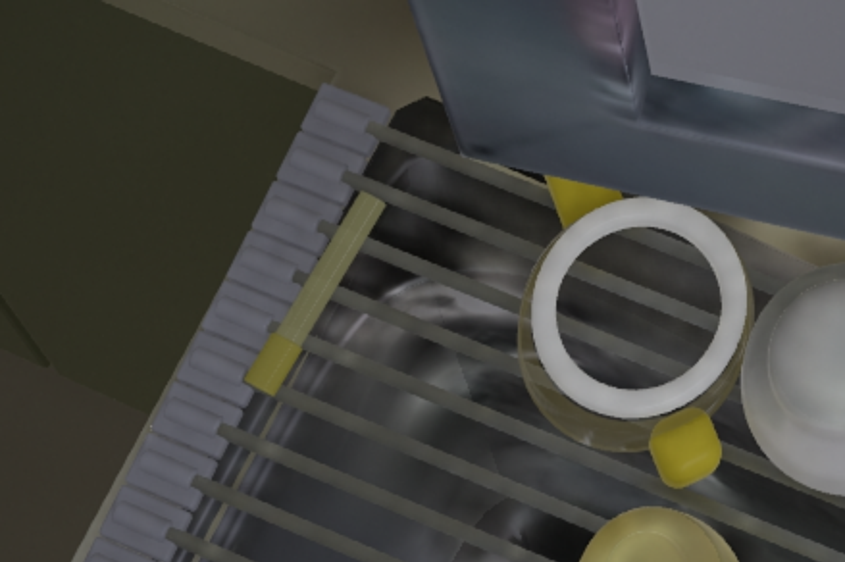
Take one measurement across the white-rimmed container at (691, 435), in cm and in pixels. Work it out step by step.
Actual span ≈ 7.6 cm
Edges: (519, 311), (742, 360)
Apparent span = √((742 − 519)² + (360 − 311)²) = 228 px
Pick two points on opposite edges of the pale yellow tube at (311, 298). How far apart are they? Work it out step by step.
Actual span ≈ 7.8 cm
Edges: (258, 388), (373, 196)
Apparent span = √((373 − 258)² + (388 − 196)²) = 224 px
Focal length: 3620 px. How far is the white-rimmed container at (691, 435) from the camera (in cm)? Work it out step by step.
Depth = focal length × actual span ÷ apparent span = 3620 × 7.6 ÷ 228 = 120.7 cm
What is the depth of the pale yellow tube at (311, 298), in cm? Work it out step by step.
Depth = focal length × actual span ÷ apparent span = 3620 × 7.8 ÷ 224 = 126.1 cm
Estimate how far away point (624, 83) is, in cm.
81.7
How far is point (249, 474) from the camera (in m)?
1.231
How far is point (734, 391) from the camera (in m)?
1.208
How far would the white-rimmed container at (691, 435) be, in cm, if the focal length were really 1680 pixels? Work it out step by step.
Depth = focal length × actual span ÷ apparent span = 1680 × 7.6 ÷ 228 = 56.0 cm
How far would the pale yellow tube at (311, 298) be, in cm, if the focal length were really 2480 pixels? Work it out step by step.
Depth = focal length × actual span ÷ apparent span = 2480 × 7.8 ÷ 224 = 86.4 cm
